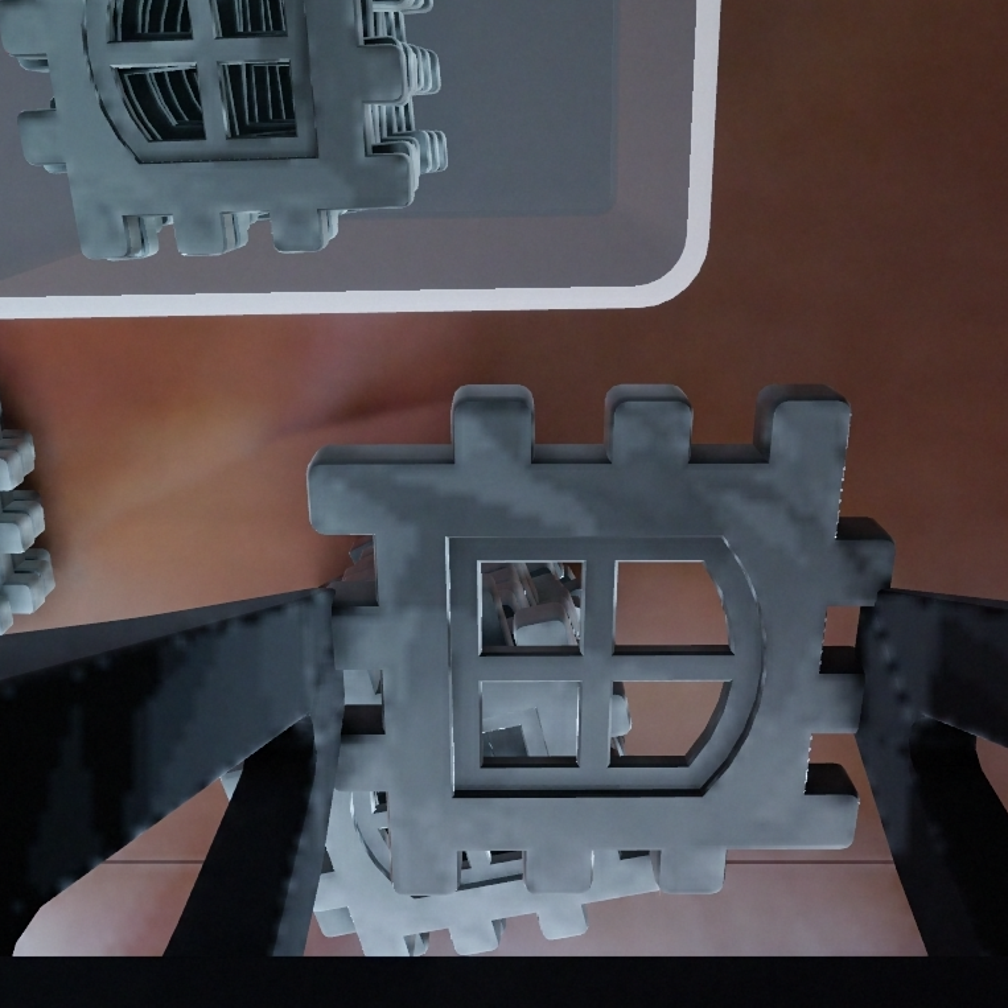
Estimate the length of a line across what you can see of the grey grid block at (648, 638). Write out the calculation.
Actual span ≈ 4.6 cm
Endpoints: (333, 640), (822, 638)
Span in pixels = √((822 - 333)² + (640 - 638)²) = 489 px
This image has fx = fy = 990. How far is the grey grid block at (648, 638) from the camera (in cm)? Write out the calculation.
Distance from the camera = focal length × actual span / span in pixels = 990 × 4.6 / 489 = 9.3 cm
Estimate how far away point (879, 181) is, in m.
0.197
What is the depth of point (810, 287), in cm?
20.4
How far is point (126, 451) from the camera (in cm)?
21.8
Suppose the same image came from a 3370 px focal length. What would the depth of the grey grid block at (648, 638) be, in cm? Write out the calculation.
Distance from the camera = focal length × actual span / span in pixels = 3370 × 4.6 / 489 = 31.7 cm
